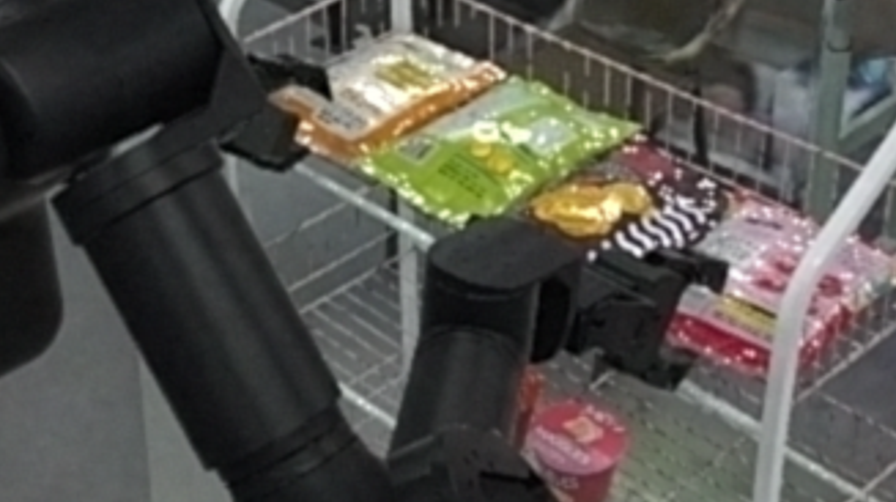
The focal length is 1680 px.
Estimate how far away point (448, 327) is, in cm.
111.1
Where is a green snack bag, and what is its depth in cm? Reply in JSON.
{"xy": [480, 168], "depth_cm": 160.1}
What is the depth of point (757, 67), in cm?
338.3
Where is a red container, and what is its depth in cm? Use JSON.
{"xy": [576, 437], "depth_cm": 163.5}
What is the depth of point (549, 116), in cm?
166.6
